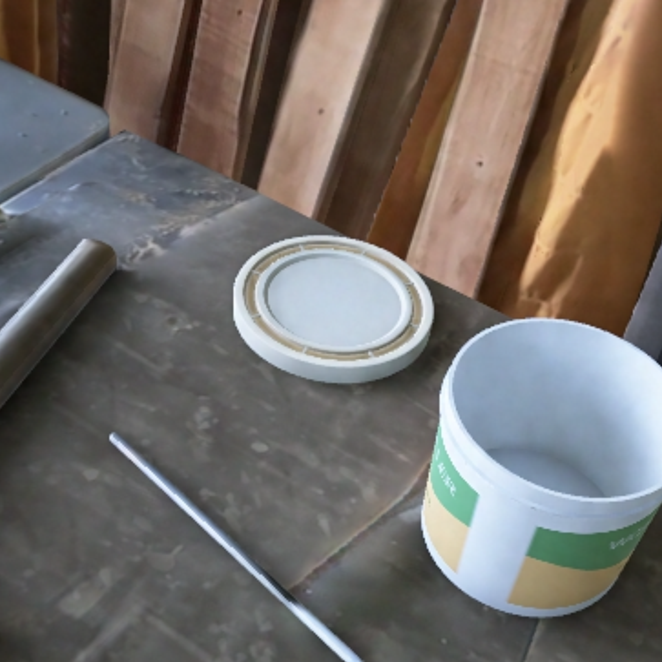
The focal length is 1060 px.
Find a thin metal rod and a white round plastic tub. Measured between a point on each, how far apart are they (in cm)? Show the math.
Thin metal rod: at (351, 661), depth ≈ 44.8 cm
White round plastic tub: at (522, 491), depth ≈ 42.1 cm
Difference in the image plane ≈ 10.2 cm
Depth difference = 44.8 - 42.1 = 2.7 cm
Total distance = sqrt(difference in the image plane^2 + depth difference^2) = sqrt(10.2^2 + 2.7^2) = 10.6 cm
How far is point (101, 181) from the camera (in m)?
0.64
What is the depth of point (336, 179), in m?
1.46
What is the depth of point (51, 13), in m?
1.69
